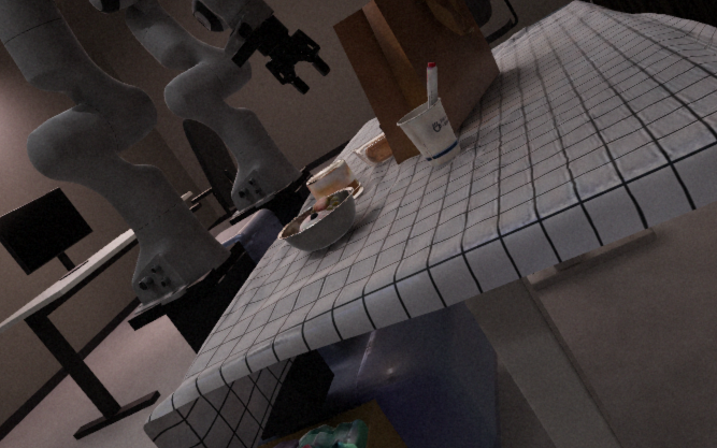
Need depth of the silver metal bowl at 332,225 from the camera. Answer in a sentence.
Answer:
Seen from the camera, the silver metal bowl at 332,225 lies at a depth of 83.2 centimeters.
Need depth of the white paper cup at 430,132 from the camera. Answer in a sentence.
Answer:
Seen from the camera, the white paper cup at 430,132 lies at a depth of 88.3 centimeters.
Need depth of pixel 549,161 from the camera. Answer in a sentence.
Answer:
Seen from the camera, pixel 549,161 lies at a depth of 64.9 centimeters.
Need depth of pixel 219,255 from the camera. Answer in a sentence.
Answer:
Seen from the camera, pixel 219,255 lies at a depth of 113.7 centimeters.
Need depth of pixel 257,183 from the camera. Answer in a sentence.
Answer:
Seen from the camera, pixel 257,183 lies at a depth of 155.7 centimeters.
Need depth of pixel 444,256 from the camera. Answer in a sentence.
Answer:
Seen from the camera, pixel 444,256 lies at a depth of 58.5 centimeters.
